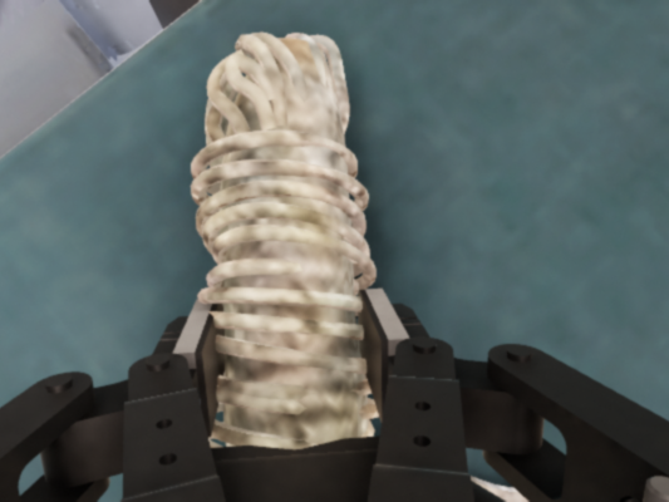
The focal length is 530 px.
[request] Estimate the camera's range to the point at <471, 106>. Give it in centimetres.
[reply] Approx. 19.2 centimetres.
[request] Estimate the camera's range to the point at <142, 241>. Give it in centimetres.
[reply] Approx. 18.0 centimetres.
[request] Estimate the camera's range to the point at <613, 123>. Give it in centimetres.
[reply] Approx. 19.6 centimetres.
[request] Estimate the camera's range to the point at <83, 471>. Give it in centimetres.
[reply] Approx. 10.3 centimetres.
